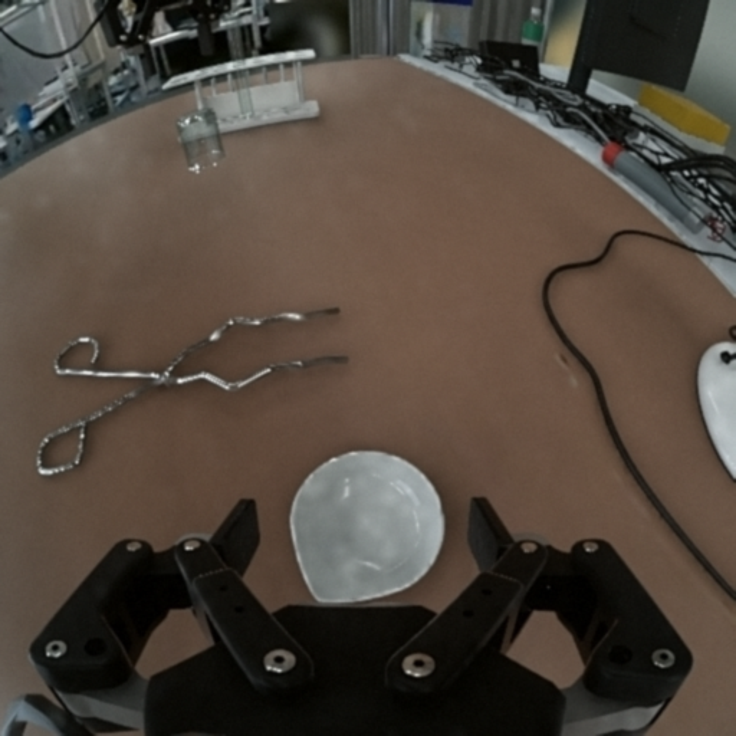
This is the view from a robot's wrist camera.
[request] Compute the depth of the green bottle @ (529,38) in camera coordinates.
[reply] about 71.2 centimeters
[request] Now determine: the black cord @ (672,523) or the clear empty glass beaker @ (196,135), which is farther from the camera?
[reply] the clear empty glass beaker
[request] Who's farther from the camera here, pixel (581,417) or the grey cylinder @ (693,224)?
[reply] the grey cylinder @ (693,224)
